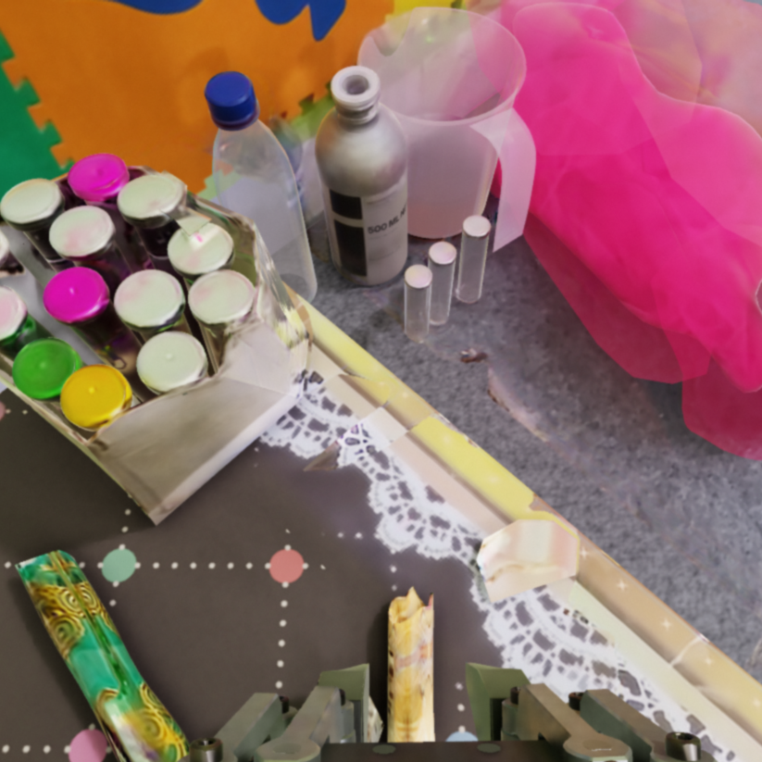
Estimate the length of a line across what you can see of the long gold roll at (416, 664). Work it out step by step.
Actual span ≈ 1.7 cm
Opposite edges: (388, 665), (433, 664)
Apparent span = √((433 - 388)² + (665 - 664)²) = 45 px
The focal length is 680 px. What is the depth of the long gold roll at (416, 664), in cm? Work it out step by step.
Distance from the camera = focal length · actual span / apparent span = 680 · 1.7 / 45 = 25.7 cm
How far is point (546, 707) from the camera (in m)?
0.133
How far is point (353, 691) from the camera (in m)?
0.171
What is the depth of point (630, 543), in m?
0.533
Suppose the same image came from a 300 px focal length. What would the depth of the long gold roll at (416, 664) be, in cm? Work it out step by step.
Distance from the camera = focal length · actual span / apparent span = 300 · 1.7 / 45 = 11.3 cm
